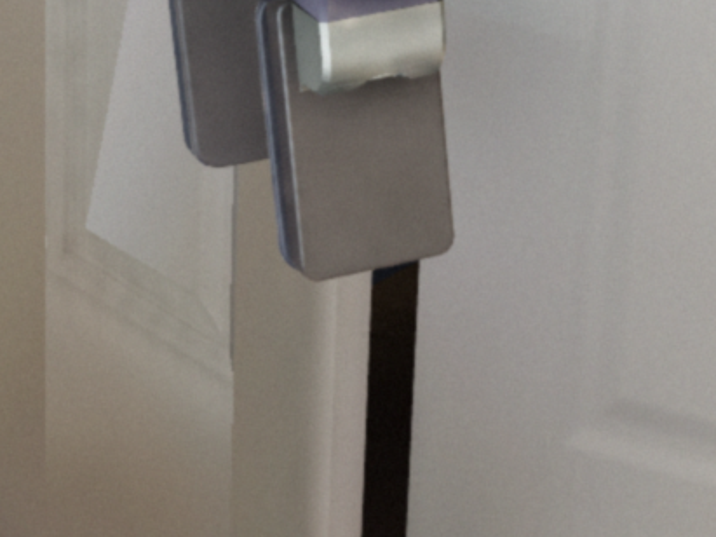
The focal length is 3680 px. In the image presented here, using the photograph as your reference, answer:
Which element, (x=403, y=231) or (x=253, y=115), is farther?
(x=253, y=115)

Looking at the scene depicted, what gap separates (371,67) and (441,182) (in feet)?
0.09

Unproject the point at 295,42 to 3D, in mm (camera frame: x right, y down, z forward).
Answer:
(-8, -28, 457)

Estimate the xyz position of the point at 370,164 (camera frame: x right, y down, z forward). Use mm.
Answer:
(2, -13, 466)

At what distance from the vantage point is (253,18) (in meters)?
0.51

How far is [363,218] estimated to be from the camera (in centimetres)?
46.8

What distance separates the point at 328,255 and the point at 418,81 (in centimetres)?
2.5

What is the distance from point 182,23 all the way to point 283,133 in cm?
4.4

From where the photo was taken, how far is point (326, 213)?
0.47 metres

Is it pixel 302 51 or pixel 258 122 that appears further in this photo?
pixel 258 122

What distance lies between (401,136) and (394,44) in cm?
2.0

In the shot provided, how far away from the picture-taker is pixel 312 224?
466 millimetres

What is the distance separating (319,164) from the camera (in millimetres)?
464

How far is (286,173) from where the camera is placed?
0.47 m

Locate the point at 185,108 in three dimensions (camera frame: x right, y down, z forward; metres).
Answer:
(-0.024, -0.022, 0.510)

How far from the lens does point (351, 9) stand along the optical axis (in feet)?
1.46

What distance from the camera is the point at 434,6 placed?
0.45 meters

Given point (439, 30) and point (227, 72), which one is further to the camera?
point (227, 72)

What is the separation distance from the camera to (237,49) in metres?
0.51
